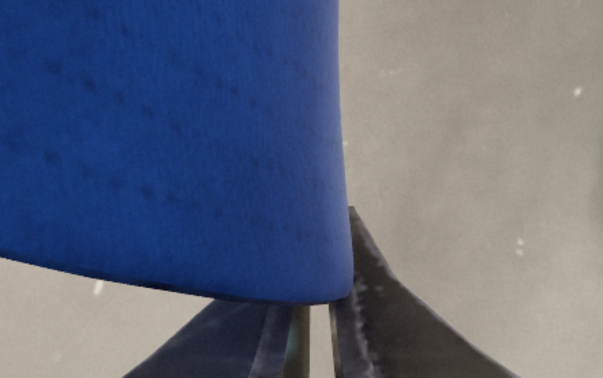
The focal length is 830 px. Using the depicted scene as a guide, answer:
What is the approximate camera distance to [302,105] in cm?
9.1

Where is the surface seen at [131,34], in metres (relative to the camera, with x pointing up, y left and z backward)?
(0.012, 0.013, -0.065)

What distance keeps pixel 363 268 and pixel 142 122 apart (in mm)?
56

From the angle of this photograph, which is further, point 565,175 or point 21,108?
point 565,175

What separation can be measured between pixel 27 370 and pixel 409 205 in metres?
0.254

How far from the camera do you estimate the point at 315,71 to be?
0.317 feet

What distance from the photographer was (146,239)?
2.43 inches

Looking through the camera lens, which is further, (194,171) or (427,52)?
(427,52)

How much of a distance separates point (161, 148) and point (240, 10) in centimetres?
2.0

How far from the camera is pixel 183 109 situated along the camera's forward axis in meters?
0.068

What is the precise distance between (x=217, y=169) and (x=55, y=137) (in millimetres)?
18

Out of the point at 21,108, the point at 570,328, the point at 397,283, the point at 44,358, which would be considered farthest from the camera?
the point at 44,358

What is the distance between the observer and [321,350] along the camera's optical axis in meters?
0.464

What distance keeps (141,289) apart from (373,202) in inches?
5.83

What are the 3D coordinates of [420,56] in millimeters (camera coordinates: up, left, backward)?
(73, -66, -457)

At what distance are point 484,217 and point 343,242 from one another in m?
0.352

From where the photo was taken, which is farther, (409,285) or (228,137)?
(409,285)

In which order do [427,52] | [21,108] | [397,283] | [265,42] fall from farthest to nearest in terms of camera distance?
1. [427,52]
2. [397,283]
3. [265,42]
4. [21,108]

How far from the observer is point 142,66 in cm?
6.5

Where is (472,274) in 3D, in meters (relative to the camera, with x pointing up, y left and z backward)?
(-0.046, -0.091, -0.442)

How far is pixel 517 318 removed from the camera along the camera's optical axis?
0.434m

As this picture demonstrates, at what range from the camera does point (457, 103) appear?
0.449 metres

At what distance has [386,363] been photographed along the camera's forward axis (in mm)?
83
